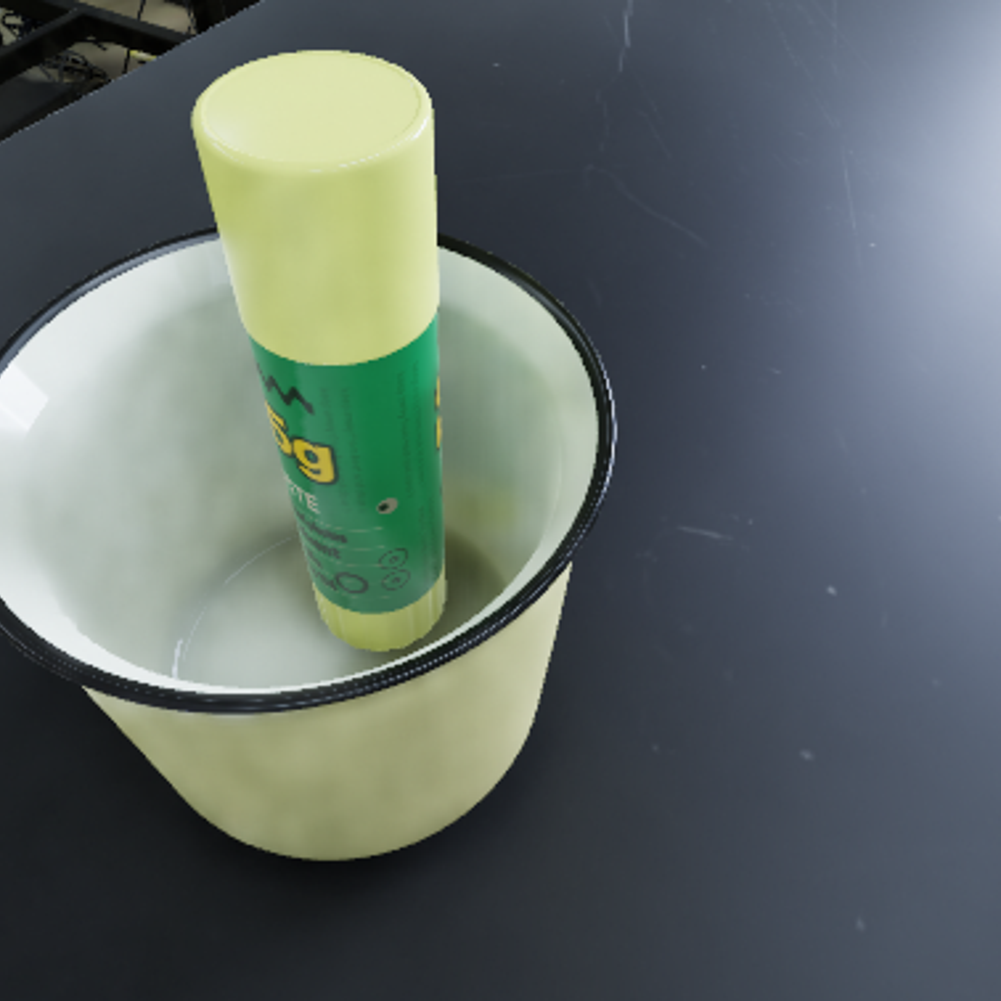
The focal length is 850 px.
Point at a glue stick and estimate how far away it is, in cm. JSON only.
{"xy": [337, 470], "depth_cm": 13.9}
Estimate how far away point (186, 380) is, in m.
0.161
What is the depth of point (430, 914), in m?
0.164
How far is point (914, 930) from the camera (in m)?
0.164
